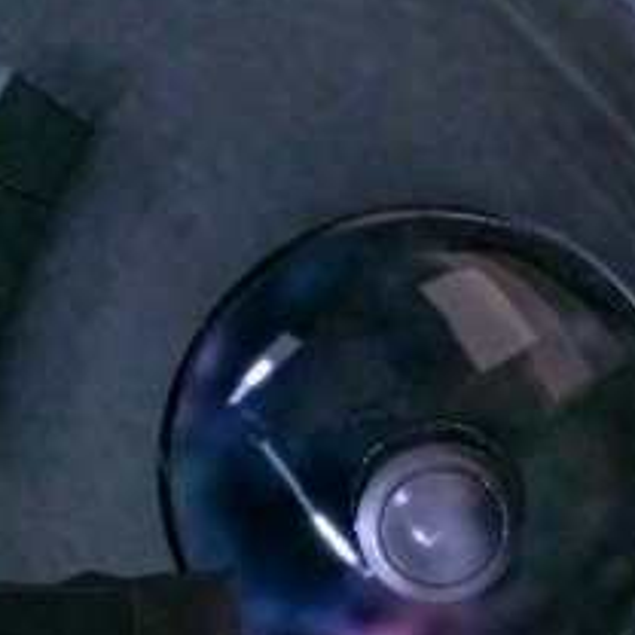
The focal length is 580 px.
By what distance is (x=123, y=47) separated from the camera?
13.8 cm

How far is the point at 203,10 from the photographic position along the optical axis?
13.5cm

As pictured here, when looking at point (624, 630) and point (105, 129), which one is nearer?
point (624, 630)

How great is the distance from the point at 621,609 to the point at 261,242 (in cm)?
11.0

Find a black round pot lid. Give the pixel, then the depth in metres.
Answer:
[523, 493], 0.094 metres

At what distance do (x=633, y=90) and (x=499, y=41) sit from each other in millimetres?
34

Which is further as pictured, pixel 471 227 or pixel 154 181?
pixel 154 181

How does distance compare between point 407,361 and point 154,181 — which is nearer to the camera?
point 407,361

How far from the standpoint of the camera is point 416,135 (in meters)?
0.123

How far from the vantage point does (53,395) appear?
132 millimetres

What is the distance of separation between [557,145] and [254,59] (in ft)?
0.238

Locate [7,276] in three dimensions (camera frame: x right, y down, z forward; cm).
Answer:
(-7.5, -1.4, 12.7)

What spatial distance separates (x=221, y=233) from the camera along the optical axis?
0.128 m

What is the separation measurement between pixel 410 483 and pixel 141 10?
0.452 ft

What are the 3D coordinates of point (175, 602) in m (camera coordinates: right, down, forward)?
(-0.019, 0.034, 0.063)

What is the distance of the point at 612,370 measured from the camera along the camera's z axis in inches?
3.86

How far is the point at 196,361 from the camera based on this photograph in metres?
0.117

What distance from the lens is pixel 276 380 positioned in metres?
0.107
